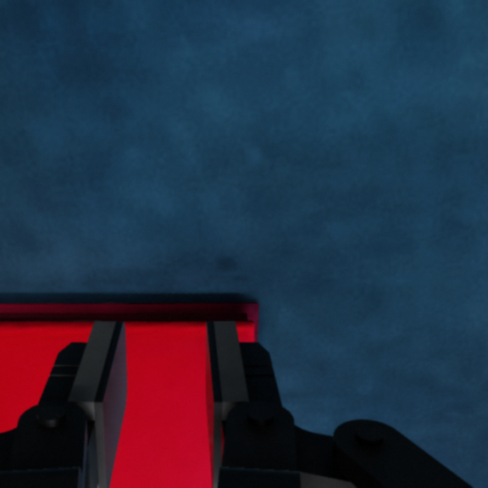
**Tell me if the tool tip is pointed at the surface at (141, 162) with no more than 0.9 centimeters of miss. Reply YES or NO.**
NO

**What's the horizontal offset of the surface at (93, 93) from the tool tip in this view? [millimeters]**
Left 31 millimeters

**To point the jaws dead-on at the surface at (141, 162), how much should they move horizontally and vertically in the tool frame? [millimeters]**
Left 14 millimeters and up 15 millimeters

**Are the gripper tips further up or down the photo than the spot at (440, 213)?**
Down

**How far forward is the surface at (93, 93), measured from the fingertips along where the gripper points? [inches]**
5.1 inches

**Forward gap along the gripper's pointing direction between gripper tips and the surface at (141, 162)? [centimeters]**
13.3 centimeters

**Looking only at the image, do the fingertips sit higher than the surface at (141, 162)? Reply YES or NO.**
NO

